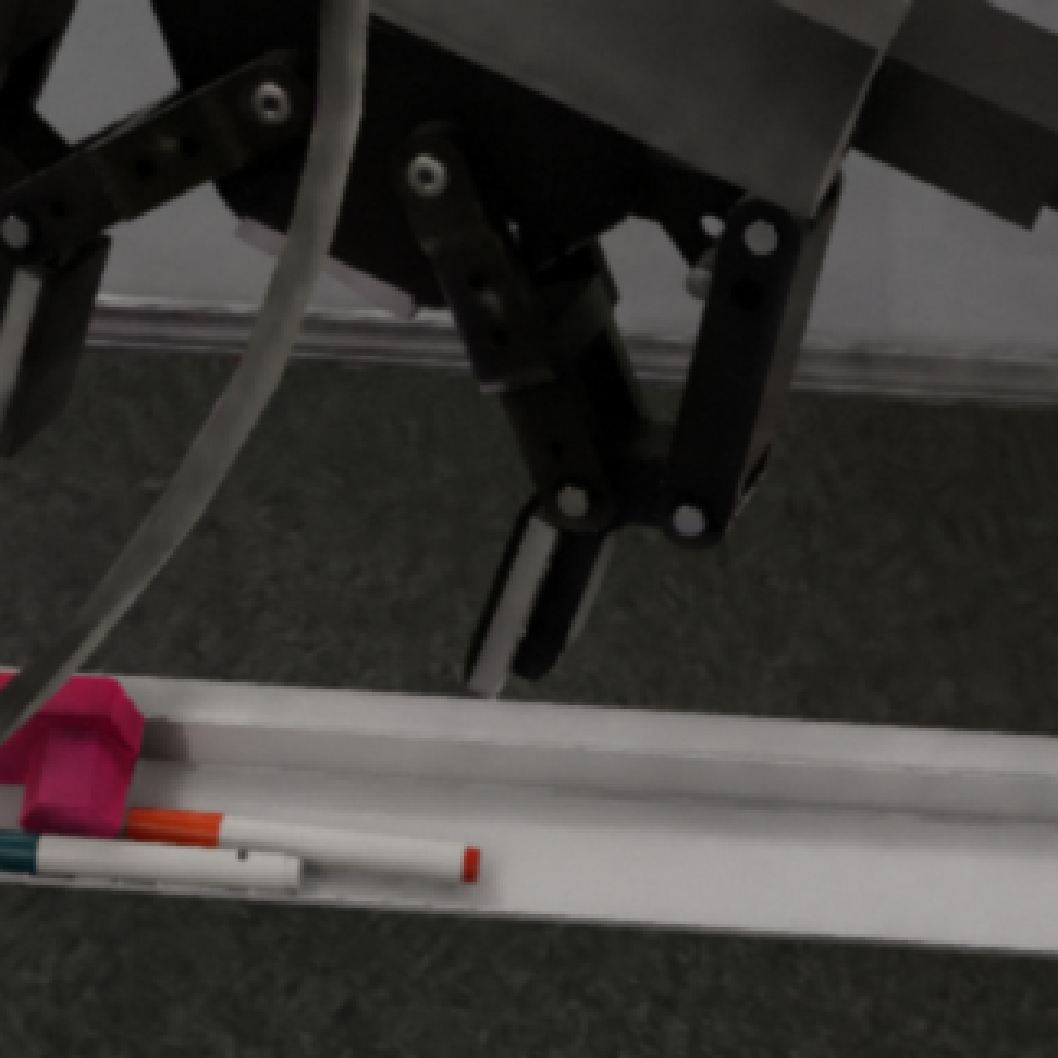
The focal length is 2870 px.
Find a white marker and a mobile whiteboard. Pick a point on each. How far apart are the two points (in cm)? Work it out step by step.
White marker: pixel (468, 866), depth ≈ 108.1 cm
Mobile whiteboard: pixel (955, 834), depth ≈ 110.9 cm
Gap across the image ≈ 18.8 cm
Depth gap = 110.9 − 108.1 = 2.8 cm
Total distance = √(gap across the image² + depth gap²) = √(18.8² + 2.8²) = 19.0 cm
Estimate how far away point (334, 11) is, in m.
0.249
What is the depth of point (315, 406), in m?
2.436
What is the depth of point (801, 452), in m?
2.391
